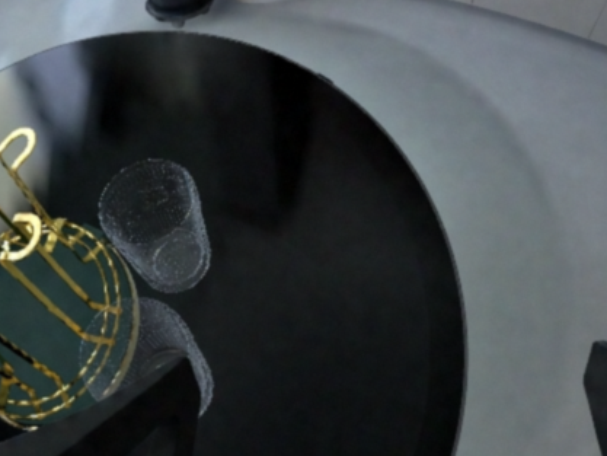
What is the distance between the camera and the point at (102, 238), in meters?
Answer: 0.42 meters
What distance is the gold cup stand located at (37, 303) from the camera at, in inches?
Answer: 15 inches
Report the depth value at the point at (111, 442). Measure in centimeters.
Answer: 7 centimeters
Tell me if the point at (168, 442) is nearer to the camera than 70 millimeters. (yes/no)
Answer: no
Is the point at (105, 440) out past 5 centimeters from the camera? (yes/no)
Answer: yes
